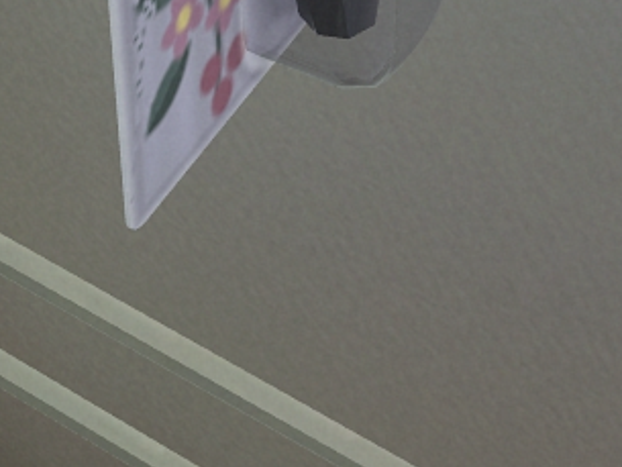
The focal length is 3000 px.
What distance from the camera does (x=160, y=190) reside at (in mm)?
348

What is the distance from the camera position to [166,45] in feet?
1.080

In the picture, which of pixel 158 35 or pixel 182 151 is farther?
pixel 182 151

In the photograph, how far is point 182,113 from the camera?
343 millimetres

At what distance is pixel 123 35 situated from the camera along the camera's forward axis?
317mm

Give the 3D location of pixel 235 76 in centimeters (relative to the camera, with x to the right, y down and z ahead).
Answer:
(-0.9, -1.8, 35.2)

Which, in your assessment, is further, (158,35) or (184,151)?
(184,151)

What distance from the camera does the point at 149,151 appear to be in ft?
1.114

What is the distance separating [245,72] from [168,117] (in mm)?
18

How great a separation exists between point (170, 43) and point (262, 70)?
0.031 metres

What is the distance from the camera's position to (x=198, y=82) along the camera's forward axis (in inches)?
13.50

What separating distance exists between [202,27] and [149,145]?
1.5 centimetres

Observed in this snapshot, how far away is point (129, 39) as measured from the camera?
0.319 metres

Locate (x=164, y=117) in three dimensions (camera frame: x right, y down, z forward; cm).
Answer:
(-1.7, -1.3, 33.8)

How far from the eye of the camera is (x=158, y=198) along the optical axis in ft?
1.143

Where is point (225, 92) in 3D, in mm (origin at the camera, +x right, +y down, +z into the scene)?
(-10, -16, 352)

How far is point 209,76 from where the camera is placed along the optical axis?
1.131 ft

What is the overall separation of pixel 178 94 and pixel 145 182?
0.037 feet
